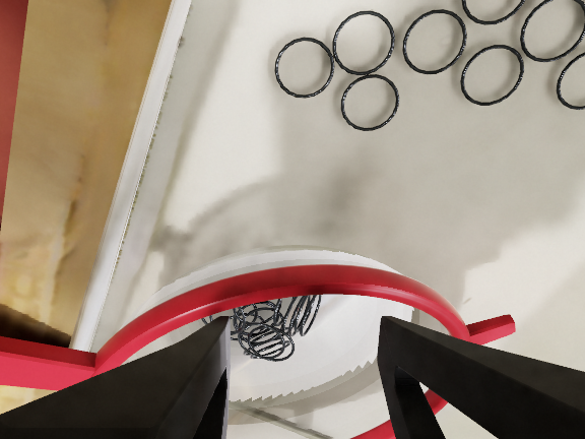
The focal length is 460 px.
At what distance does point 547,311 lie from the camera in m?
0.206

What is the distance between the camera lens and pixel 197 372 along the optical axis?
6.8 cm

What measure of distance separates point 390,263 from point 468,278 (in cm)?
3.4

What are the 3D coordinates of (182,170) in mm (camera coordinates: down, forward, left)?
(-18, 167, 41)

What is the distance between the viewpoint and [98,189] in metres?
0.103

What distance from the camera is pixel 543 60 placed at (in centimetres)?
14.8

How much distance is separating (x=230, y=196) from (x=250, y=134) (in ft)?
0.086

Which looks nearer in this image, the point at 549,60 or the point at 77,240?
the point at 77,240

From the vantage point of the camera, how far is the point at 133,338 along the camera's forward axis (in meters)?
0.119

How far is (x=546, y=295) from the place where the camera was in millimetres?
201

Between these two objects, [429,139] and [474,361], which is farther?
[429,139]

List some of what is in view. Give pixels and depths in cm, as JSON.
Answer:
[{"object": "dark metal ring", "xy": [334, 40], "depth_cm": 14.2}]

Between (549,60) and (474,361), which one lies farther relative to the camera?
(549,60)

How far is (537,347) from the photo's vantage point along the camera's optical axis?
0.714 ft

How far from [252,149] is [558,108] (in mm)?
102

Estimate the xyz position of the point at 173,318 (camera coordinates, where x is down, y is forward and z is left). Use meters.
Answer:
(0.025, 0.116, 0.031)

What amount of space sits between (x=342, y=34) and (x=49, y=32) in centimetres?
8.8

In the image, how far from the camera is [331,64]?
0.480 feet
